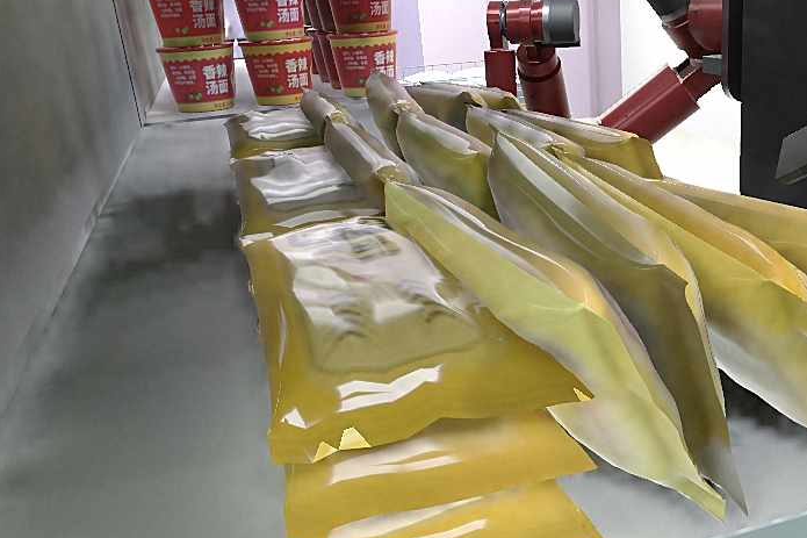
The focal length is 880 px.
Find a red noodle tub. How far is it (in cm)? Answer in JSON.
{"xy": [213, 73], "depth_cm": 132.8}
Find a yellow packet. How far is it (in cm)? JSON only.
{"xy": [640, 416], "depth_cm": 26.1}
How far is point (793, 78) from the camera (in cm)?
93.0
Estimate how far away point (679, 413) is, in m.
0.281
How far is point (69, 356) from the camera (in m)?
0.450
